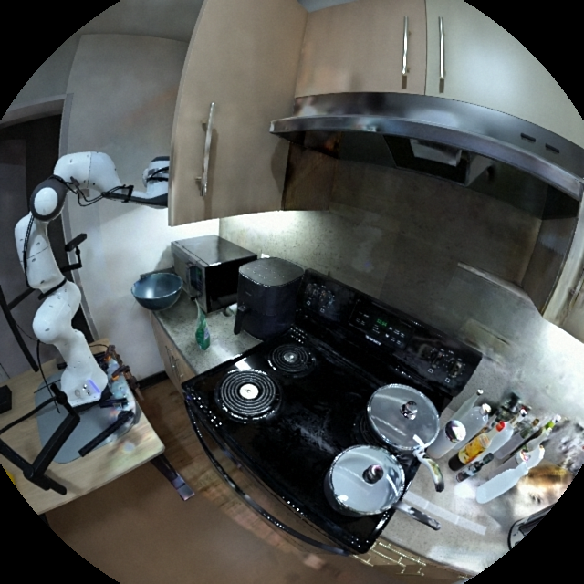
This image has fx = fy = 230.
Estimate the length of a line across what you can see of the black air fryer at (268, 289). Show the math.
Physical size ≈ 40.3 cm
Edge pixels: (259, 340), (274, 257)
Size in the image = √((274 - 259)² + (340 - 257)²) = 84 px
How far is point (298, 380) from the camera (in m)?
0.80
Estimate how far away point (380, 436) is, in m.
0.53
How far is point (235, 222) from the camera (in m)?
1.38
